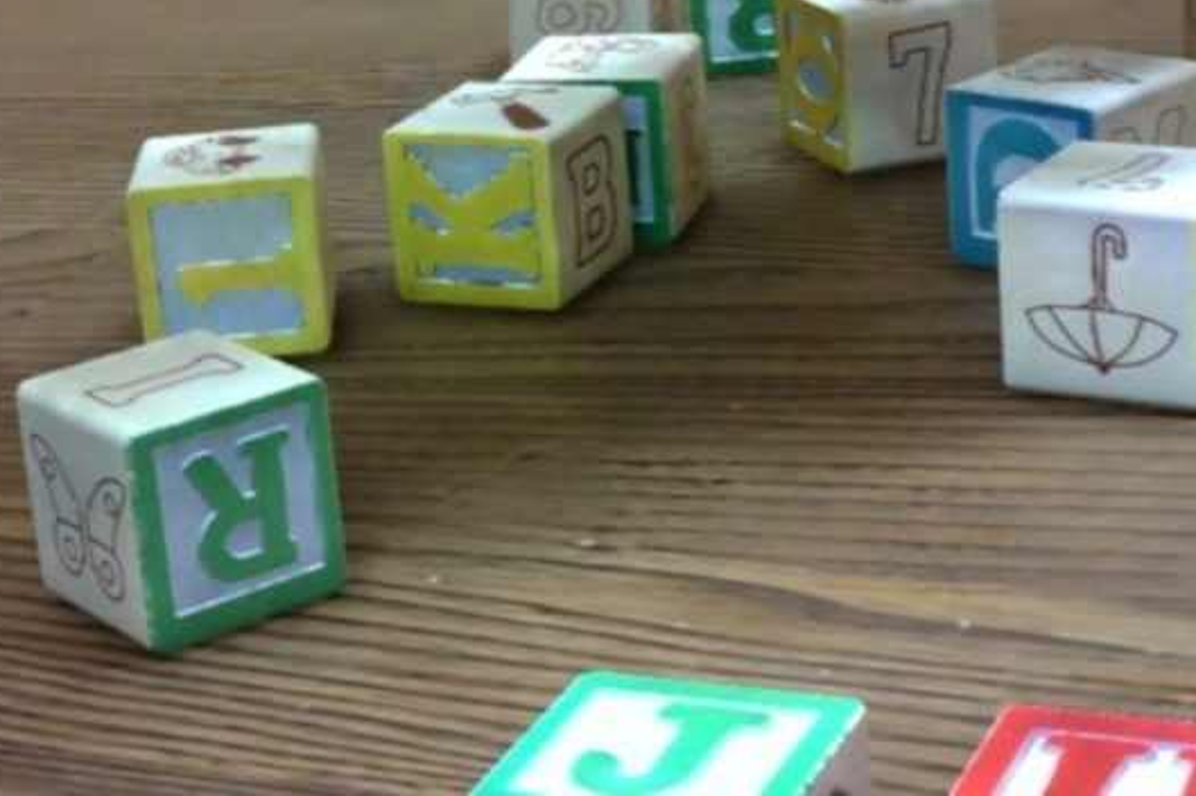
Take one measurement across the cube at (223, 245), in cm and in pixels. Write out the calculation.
Physical size ≈ 3.3 cm
Opposite edges: (133, 254), (329, 236)
Size in pixels = sqrt((329 - 133)^2 + (254 - 236)^2) = 197 px
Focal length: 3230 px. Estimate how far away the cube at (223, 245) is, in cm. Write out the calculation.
Distance = focal length * physical size / size in pixels = 3230 * 3.3 / 197 = 54.1 cm
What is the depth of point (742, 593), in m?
0.41
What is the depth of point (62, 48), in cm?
74.0
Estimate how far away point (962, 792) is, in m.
0.29
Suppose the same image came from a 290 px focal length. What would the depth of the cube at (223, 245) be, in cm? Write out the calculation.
Distance = focal length * physical size / size in pixels = 290 * 3.3 / 197 = 4.9 cm
